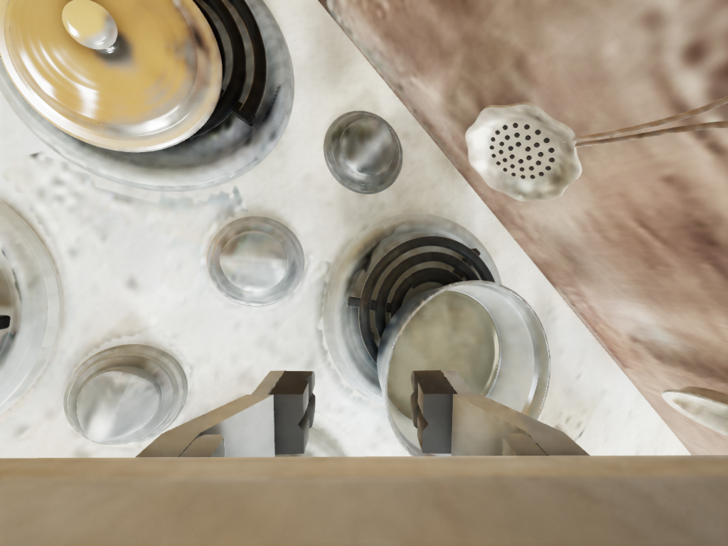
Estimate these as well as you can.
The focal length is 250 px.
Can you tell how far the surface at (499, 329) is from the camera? 154 millimeters
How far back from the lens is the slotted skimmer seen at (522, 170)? 115 millimeters
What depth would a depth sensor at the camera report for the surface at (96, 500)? 29 millimeters
